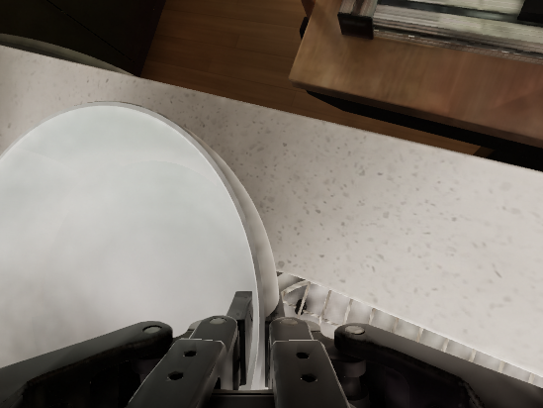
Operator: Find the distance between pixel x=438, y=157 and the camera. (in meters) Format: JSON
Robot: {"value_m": 0.192}
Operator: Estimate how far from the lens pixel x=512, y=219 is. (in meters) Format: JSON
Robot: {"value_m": 0.178}
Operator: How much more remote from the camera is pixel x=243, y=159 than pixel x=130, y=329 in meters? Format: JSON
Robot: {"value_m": 0.136}
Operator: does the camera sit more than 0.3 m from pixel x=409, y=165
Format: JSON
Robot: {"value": false}
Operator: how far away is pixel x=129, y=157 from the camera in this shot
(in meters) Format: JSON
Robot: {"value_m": 0.193}
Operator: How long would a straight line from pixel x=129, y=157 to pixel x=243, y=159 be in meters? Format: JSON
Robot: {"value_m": 0.074}
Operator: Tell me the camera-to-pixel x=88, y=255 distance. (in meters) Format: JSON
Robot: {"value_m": 0.214}
